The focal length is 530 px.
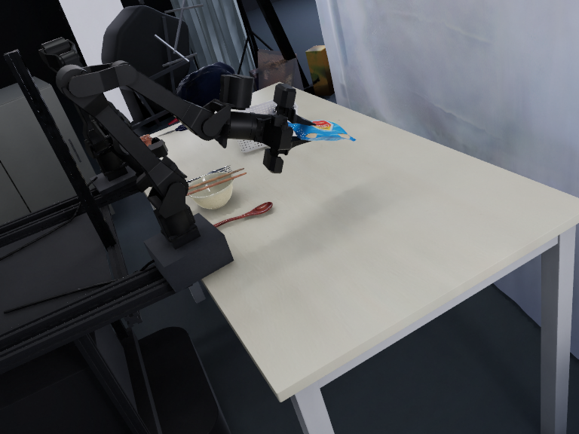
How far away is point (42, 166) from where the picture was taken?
110.99 inches

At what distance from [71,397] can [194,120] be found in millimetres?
796

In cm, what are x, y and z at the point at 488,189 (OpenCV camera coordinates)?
(42.9, -5.9, 113.0)

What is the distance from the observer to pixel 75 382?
51.45 inches

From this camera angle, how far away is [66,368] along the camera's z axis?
4.335 ft

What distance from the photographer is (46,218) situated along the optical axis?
156.5cm

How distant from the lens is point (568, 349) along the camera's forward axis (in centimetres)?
120.9

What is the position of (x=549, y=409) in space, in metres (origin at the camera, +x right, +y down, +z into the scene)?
(0.652, 0.482, 1.315)

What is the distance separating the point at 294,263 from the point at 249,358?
0.97m

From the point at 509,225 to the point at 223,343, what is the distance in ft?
4.32

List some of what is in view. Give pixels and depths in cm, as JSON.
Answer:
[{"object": "blue snack bag", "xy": [310, 132], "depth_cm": 113.0}, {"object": "dark red utensil", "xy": [260, 210], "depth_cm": 128.6}]

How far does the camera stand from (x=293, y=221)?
1217 mm

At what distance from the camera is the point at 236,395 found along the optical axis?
5.906ft

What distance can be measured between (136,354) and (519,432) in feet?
3.87

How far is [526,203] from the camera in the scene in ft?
3.46

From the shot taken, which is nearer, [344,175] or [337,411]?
[344,175]

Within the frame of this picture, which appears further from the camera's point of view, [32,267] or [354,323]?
[32,267]

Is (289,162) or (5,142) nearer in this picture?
(289,162)
